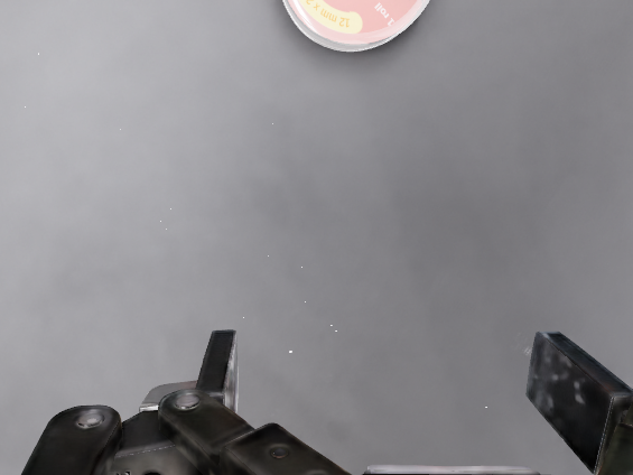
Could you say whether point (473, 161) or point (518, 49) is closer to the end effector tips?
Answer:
point (473, 161)
